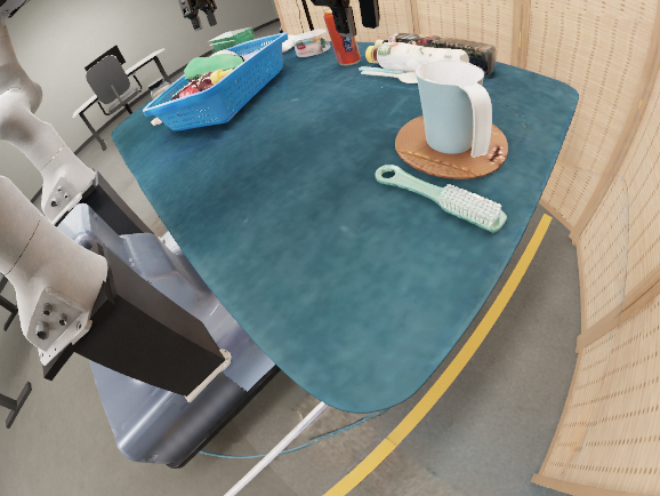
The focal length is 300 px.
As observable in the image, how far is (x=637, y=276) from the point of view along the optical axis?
0.456m

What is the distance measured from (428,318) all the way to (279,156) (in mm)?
324

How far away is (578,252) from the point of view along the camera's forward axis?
86.6cm

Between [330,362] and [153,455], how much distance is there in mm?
784

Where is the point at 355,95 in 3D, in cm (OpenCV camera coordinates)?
(4.6, -28.3, 49.9)

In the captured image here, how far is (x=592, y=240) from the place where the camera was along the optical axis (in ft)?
2.511

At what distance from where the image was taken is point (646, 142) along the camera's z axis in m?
0.415

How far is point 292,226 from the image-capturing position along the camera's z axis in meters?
0.339

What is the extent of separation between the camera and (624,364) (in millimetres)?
408

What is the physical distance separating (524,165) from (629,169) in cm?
66.7

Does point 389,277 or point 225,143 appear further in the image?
point 225,143

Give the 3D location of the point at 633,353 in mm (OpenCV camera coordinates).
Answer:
(685, 247, 385)

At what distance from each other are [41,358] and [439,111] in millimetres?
699

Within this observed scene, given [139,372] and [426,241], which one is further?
[139,372]

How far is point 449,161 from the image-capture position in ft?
1.095

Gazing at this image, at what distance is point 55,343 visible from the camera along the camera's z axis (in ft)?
1.020

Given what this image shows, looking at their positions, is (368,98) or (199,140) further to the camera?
(199,140)
